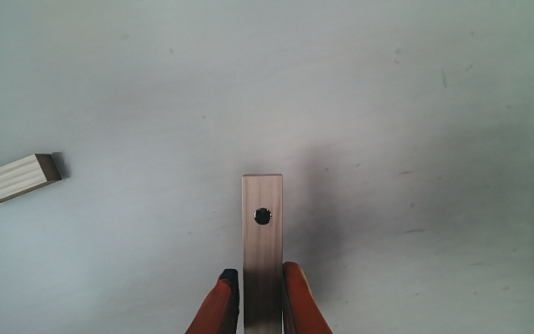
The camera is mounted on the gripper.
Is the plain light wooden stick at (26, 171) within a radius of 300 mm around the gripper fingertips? yes
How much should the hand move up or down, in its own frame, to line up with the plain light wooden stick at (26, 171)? up 46 mm
